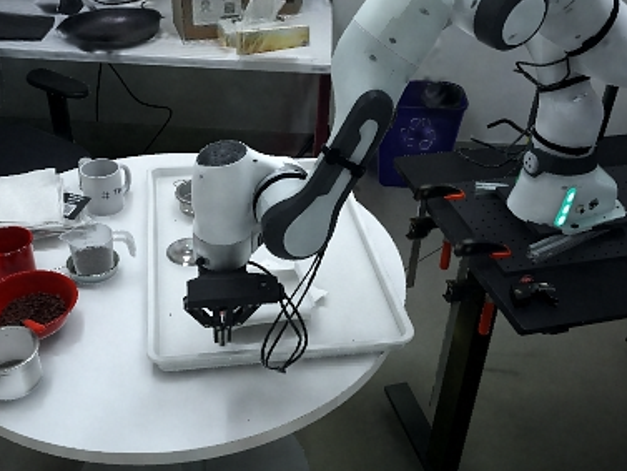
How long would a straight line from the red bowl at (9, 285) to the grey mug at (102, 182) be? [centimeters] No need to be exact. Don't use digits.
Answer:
Thirty-one centimetres
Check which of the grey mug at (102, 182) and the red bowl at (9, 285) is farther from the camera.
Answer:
The grey mug
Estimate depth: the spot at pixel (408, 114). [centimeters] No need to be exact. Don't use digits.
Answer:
Two hundred eighty-seven centimetres
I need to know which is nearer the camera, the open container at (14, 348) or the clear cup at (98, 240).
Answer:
The open container
